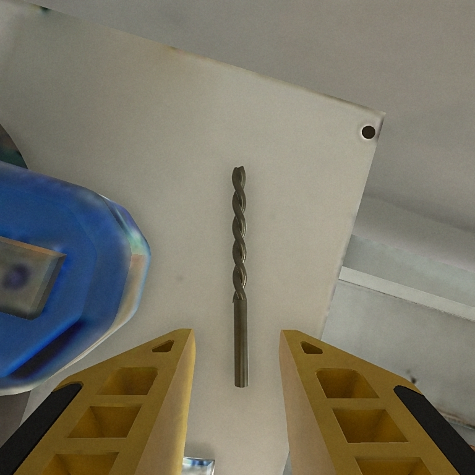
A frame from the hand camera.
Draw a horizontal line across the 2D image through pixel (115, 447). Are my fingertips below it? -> Nope
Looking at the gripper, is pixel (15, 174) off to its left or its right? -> Left
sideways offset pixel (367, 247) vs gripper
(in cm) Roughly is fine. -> 7 centimetres to the right
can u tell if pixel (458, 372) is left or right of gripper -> Right
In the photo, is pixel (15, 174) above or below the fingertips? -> Above
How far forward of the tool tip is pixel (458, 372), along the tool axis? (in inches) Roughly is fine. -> 5 inches
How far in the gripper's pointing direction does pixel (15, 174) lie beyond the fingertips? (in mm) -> 20 millimetres
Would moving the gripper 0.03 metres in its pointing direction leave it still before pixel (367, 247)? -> Yep
